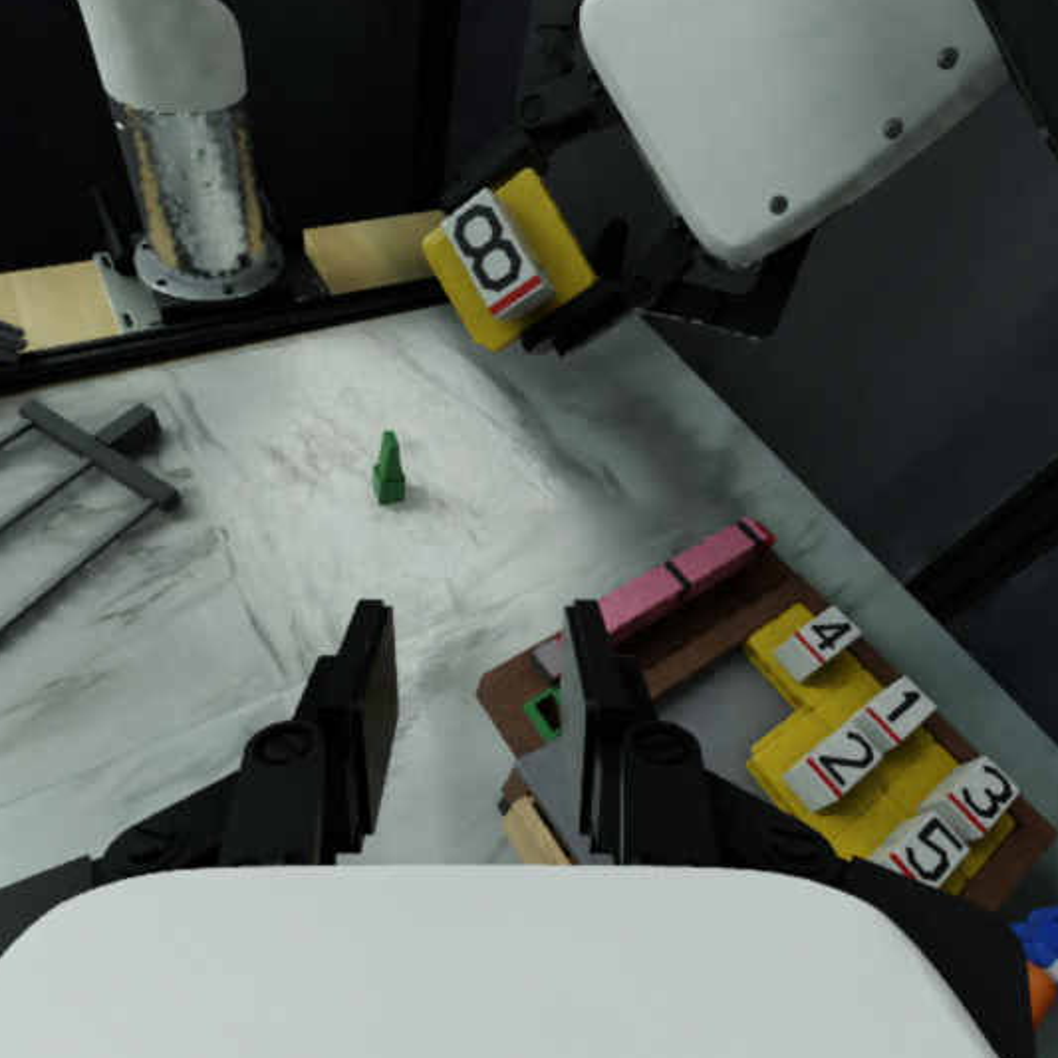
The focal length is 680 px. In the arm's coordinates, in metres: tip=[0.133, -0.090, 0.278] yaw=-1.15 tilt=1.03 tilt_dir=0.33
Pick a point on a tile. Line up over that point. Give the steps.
Tile: at (493, 276)
Where the gripper would land: (410, 873)
Error right in the picture ≈ 0.003 m
Error up in the picture ≈ 0.136 m
Picture right, in the arm's axes = (cos(yaw), sin(yaw)) = (cos(-1.15), sin(-1.15)) = (0.408, -0.913)
Picture up, in the arm's axes = (-sin(yaw), cos(yaw)) = (0.913, 0.408)
Move = error right × picture right + error up × picture up = 0.003 × (0.408, -0.913) + 0.136 × (0.913, 0.408) = (0.125, 0.053) m
New position = tip + move = (0.133, -0.090) + (0.125, 0.053) = (0.258, -0.037) m
Distance to move = √(0.125² + 0.053²) = 0.136 m
Already lined up (within 0.02 m)? 0.136 ≥ 0.02, so no
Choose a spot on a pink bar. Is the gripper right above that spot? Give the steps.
Pink bar: at (636, 598)
Where the gripper would land: (410, 873)
Error right in the picture ≈ 0.104 m
Error up in the picture ≈ 0.112 m
Picture right, in the arm's axes = (cos(yaw), sin(yaw)) = (cos(-1.15), sin(-1.15)) = (0.408, -0.913)
Picture up, in the arm's axes = (-sin(yaw), cos(yaw)) = (0.913, 0.408)
Move = error right × picture right + error up × picture up = 0.104 × (0.408, -0.913) + 0.112 × (0.913, 0.408) = (0.145, -0.049) m
New position = tip + move = (0.133, -0.090) + (0.145, -0.049) = (0.278, -0.139) m
Distance to move = √(0.145² + (-0.049)²) = 0.153 m
Lined up (within 0.02 m)? 0.153 ≥ 0.02, so no
